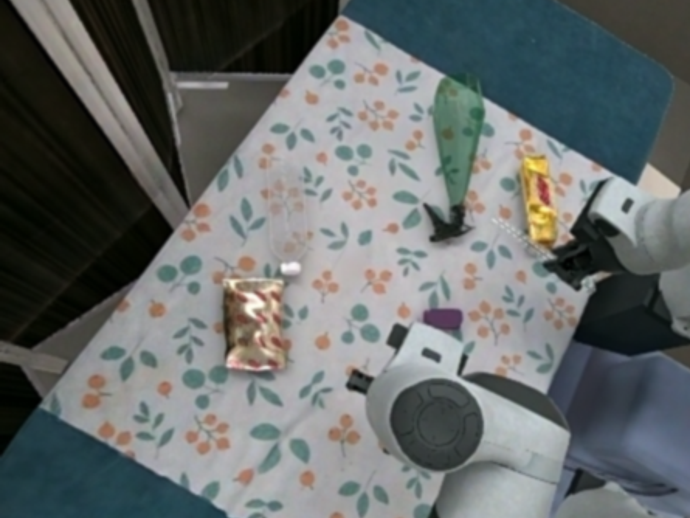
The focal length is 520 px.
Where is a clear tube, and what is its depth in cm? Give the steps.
Pixel: (514, 233)
Opposite edges: (493, 217), (549, 258)
Apparent size = √((549 - 493)² + (258 - 217)²) = 69 px
True size ≈ 11.1 cm
Depth = focal length · true size / apparent size = 520 · 11.1 / 69 = 83.7 cm
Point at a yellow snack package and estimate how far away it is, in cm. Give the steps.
Pixel: (534, 189)
Opposite edges: (525, 204), (555, 200)
Apparent size = √((555 - 525)² + (204 - 200)²) = 30 px
True size ≈ 5.8 cm
Depth = focal length · true size / apparent size = 520 · 5.8 / 30 = 100.5 cm
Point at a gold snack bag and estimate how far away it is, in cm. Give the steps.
Pixel: (255, 338)
Opposite edges: (253, 277), (255, 368)
Apparent size = √((255 - 253)² + (368 - 277)²) = 91 px
True size ≈ 14.9 cm
Depth = focal length · true size / apparent size = 520 · 14.9 / 91 = 85.1 cm
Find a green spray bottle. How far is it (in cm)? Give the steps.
Pixel: (459, 132)
Opposite edges: (436, 138), (479, 138)
Apparent size = 479 - 436 = 43 px
True size ≈ 8.0 cm
Depth = focal length · true size / apparent size = 520 · 8.0 / 43 = 96.7 cm
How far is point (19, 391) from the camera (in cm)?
115.7
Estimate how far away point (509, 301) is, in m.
0.959
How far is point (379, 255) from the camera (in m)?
0.934
